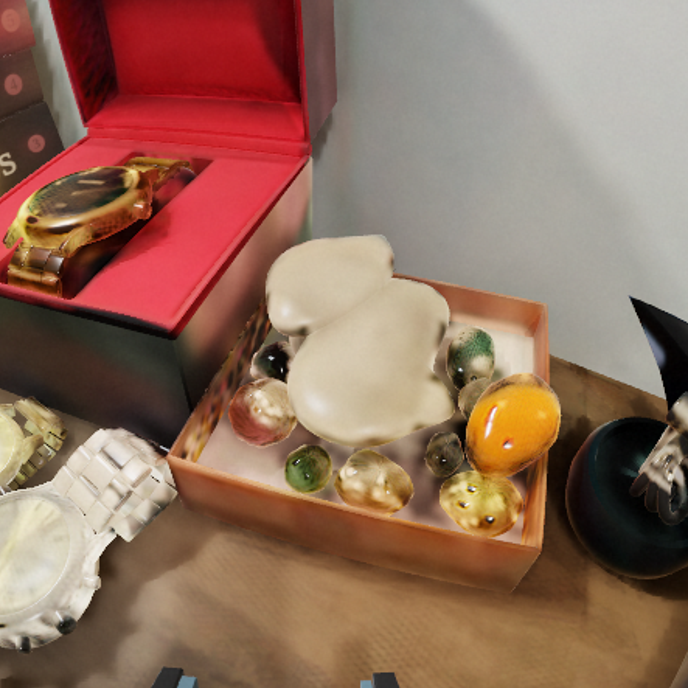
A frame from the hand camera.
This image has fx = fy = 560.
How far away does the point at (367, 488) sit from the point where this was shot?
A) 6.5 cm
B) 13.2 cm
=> B)
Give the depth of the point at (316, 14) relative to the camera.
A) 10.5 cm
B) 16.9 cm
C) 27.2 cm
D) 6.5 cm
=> B)
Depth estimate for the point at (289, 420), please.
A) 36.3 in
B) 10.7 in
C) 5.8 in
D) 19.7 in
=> C)
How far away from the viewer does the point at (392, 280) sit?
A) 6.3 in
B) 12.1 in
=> A)
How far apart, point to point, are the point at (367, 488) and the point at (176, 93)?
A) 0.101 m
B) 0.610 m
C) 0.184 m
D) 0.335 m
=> C)
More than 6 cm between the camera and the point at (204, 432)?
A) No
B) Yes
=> B)
